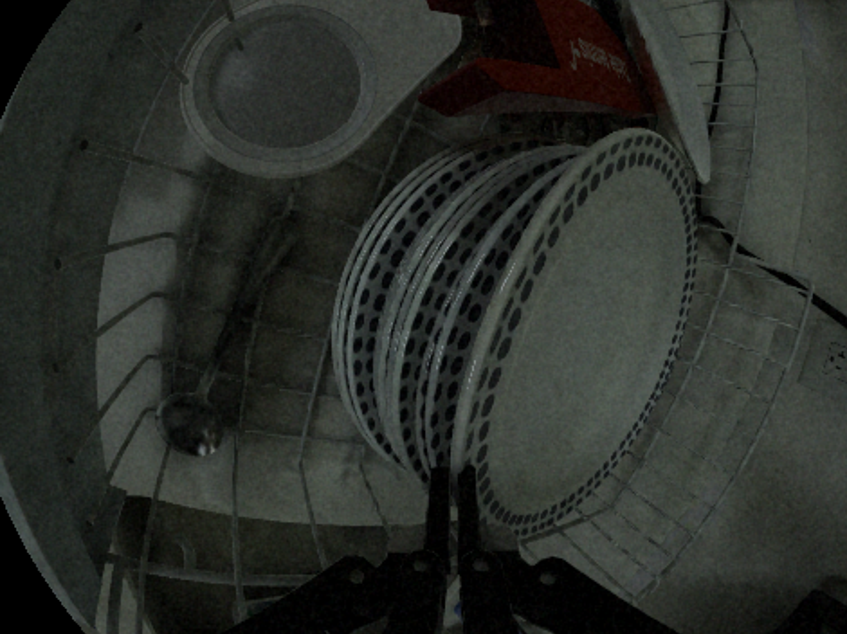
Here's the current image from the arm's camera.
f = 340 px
Starting from the current fingertip position, how should the arm move in the gripper frame to reach the white plastic container at [336, 65] in metres? Round it. Tell me briefly.
That's 0.06m to the left, 0.18m up and 0.09m forward.
Starting from the current fingertip position, how should the arm move in the gripper frame to reach the black power cord at [822, 305] in metres? Round it. Tell me briefly.
That's 0.33m to the right, 0.04m up and 0.08m forward.
